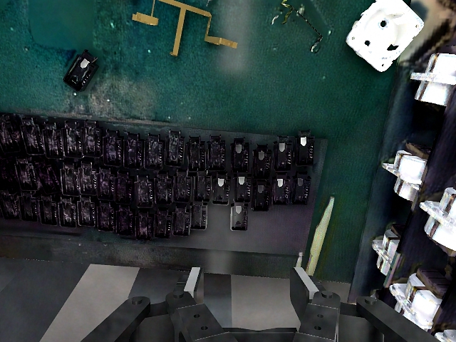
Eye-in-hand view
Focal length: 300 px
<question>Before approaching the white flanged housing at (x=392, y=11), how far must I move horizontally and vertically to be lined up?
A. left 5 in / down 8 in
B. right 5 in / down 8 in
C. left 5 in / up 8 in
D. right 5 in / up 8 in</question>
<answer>D</answer>
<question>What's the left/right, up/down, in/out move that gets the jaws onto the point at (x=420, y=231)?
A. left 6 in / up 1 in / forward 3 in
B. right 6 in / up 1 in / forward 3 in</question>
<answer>B</answer>
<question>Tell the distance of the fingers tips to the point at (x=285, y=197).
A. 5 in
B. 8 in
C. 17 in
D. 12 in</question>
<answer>A</answer>
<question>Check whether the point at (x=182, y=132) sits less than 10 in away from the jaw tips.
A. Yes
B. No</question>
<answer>A</answer>
